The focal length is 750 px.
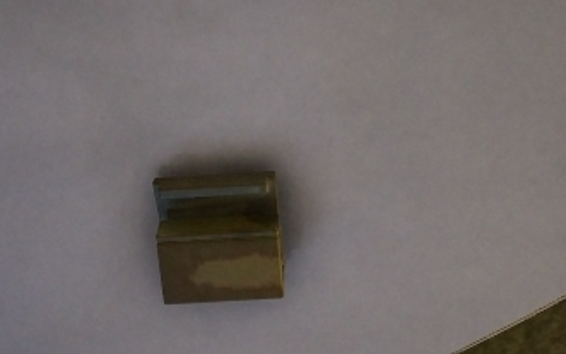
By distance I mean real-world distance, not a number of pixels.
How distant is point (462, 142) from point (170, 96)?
0.332ft

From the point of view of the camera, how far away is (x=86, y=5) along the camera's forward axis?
0.23m

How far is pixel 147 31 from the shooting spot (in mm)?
239

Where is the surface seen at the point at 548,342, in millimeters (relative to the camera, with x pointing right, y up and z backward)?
(452, -282, -1282)

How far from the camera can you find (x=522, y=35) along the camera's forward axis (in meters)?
0.24

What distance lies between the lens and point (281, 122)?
0.840 ft

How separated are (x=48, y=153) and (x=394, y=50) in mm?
123

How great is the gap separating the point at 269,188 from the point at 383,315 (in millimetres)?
78

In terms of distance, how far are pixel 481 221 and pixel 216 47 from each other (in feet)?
0.38

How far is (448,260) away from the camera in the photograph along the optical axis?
0.29 m

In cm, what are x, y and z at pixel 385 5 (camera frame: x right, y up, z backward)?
(3.2, 5.4, -23.4)

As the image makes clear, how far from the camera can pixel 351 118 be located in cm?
25.5

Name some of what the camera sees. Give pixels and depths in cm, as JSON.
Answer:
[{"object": "metal block", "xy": [245, 262], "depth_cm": 26.6}]

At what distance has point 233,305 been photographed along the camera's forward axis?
0.30 meters

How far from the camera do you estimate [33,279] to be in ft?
0.96
